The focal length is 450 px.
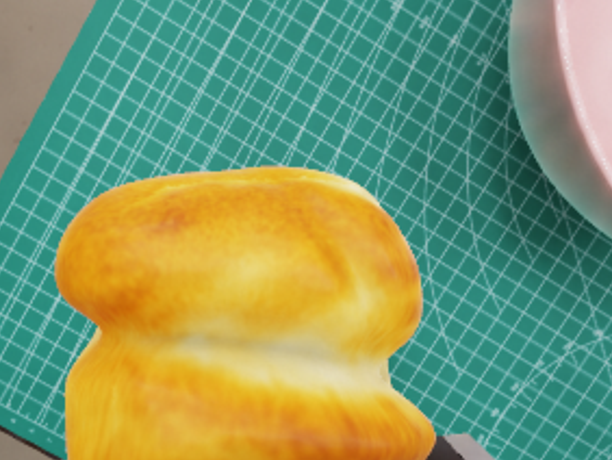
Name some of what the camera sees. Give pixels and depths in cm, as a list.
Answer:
- golden brown bread (194, 283): 5.9 cm

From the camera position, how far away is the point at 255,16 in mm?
216

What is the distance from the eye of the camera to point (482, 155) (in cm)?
22.9

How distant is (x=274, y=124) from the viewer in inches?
8.57

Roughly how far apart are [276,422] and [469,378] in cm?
20.0

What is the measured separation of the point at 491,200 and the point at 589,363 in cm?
9.7

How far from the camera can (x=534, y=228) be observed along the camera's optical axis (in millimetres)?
233

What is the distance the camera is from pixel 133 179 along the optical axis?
0.690ft

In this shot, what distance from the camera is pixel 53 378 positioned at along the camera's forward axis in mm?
207

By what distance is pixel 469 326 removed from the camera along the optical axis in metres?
0.230

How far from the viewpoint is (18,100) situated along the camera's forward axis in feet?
3.035

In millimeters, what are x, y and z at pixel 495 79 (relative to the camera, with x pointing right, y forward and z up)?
(87, 229, 69)

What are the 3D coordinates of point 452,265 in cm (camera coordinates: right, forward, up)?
(7.0, 22.8, -1.9)

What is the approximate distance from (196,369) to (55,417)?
0.647 ft
